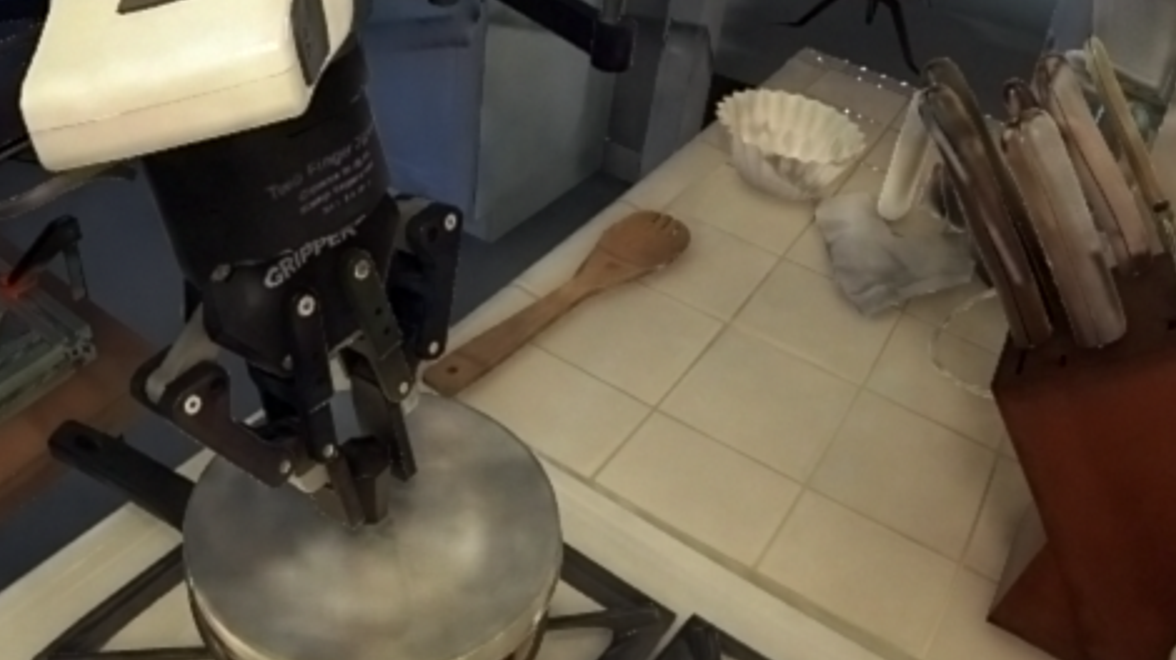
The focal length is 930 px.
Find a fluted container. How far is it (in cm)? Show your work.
Pixel: (809, 153)
Endpoints: (723, 130), (851, 162)
Apparent span = √((851 − 723)² + (162 − 130)²) = 132 px
Actual span ≈ 11.9 cm
Distance from the camera = focal length × actual span / apparent span = 930 × 11.9 / 132 = 83.8 cm
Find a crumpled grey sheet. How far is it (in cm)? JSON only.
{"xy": [866, 283], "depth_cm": 70.8}
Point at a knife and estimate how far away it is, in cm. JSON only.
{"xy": [1079, 286], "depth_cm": 36.4}
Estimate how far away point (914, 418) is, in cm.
59.6
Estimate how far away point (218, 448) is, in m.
0.275
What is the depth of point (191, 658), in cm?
40.4
